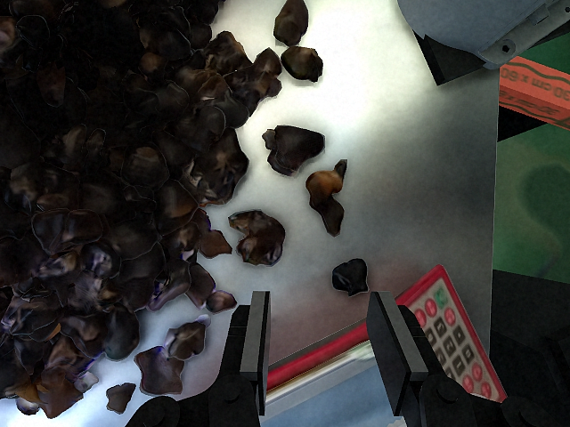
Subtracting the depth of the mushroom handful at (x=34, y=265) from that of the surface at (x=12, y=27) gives -2.3 in.
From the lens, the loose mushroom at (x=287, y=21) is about 12.2 in away.
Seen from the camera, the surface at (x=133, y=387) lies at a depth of 11.9 in.
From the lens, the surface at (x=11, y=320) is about 10.1 in away.
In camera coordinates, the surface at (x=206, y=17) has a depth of 12.3 in.
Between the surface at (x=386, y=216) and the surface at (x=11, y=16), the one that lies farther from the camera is the surface at (x=386, y=216).
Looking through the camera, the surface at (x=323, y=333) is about 12.3 in away.
